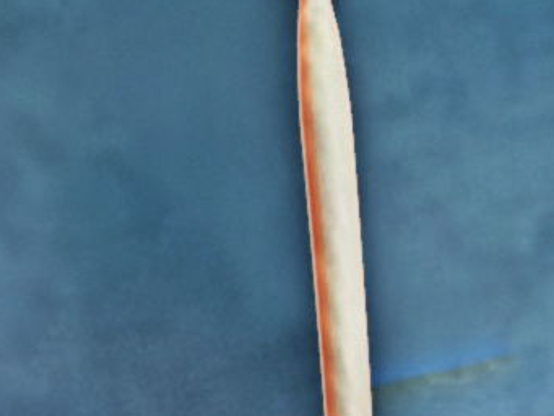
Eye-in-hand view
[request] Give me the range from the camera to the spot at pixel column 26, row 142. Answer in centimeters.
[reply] 15.5 centimeters
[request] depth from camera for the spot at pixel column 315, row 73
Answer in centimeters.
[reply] 15.2 centimeters
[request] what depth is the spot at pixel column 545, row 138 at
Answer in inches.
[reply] 7.0 inches
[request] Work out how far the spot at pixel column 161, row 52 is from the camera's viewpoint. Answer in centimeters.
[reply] 16.1 centimeters
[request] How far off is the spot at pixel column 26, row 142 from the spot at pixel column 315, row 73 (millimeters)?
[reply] 95 millimeters
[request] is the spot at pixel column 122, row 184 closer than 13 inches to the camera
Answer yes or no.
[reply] Yes
